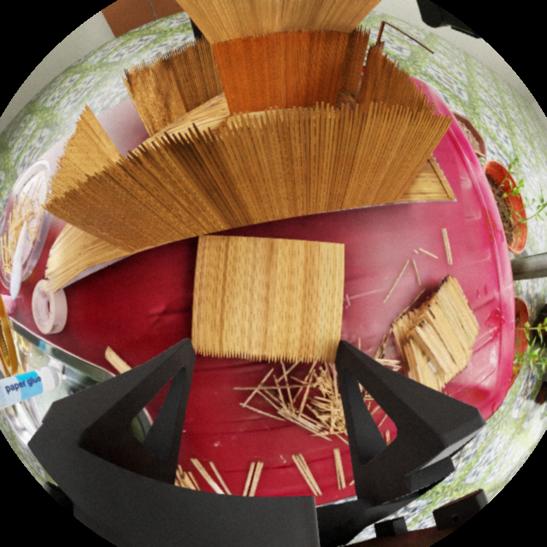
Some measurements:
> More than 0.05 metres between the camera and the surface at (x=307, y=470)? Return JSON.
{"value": true}
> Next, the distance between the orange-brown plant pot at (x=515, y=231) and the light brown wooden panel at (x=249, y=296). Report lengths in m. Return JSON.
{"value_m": 1.048}
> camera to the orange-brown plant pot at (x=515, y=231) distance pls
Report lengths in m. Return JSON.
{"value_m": 0.455}
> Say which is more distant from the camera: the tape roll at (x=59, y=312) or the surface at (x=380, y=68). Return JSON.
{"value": "tape roll at (x=59, y=312)"}
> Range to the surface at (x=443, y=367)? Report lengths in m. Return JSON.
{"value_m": 0.105}
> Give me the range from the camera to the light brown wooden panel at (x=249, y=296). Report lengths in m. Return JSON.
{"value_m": 0.108}
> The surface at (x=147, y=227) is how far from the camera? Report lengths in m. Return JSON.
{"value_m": 0.088}
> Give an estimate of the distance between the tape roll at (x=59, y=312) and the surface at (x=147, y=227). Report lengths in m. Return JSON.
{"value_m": 0.127}
